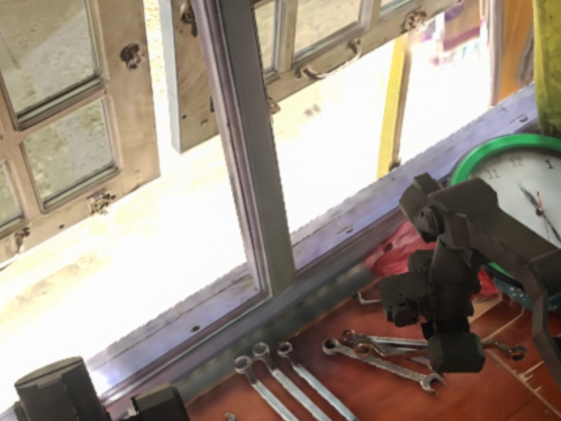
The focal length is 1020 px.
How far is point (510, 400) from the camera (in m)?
1.292
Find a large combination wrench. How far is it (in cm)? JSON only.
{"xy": [429, 379], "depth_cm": 131.9}
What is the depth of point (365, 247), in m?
1.427
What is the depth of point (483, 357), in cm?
118.4
